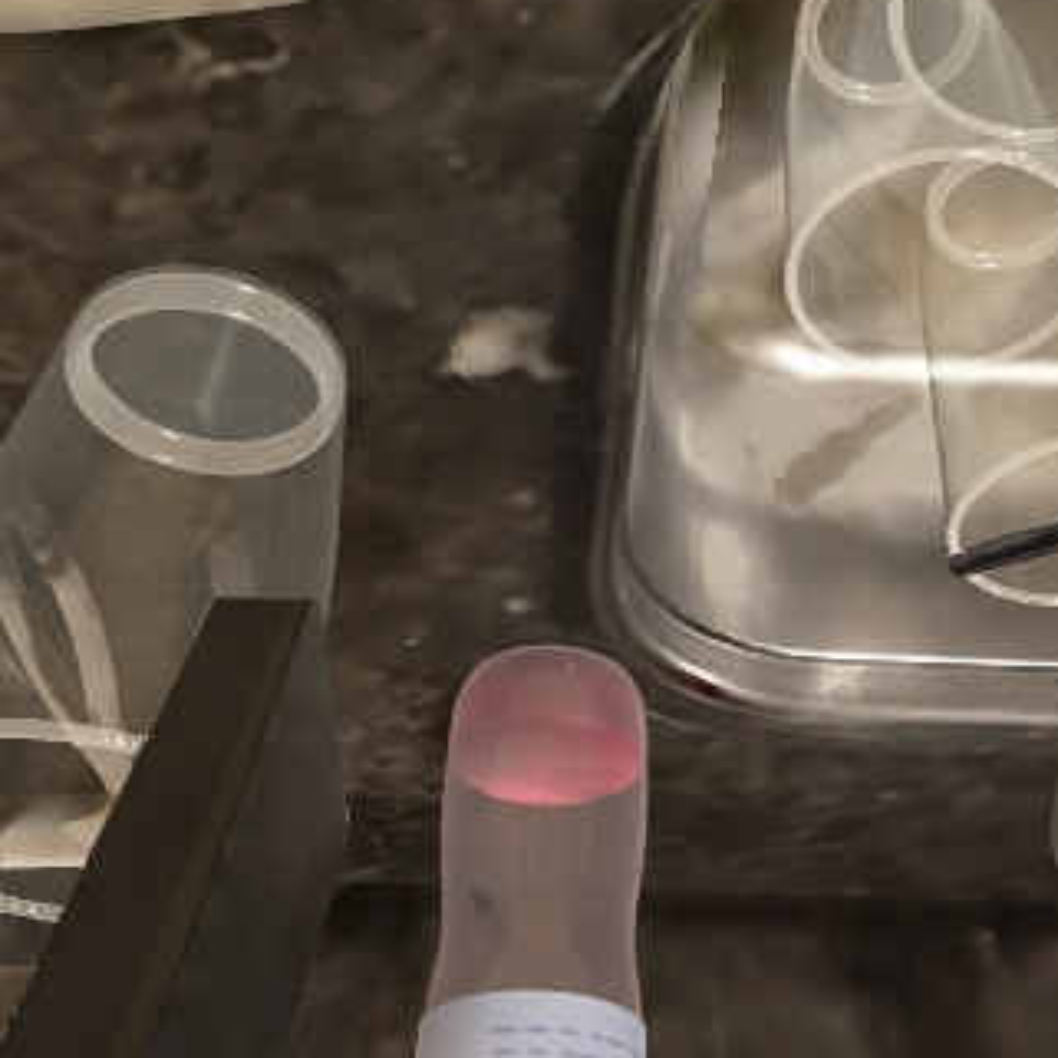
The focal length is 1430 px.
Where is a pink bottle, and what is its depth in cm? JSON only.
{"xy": [535, 911], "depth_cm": 38.8}
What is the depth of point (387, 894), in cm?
57.0
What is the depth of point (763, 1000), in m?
0.55
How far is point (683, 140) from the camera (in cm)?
47.6
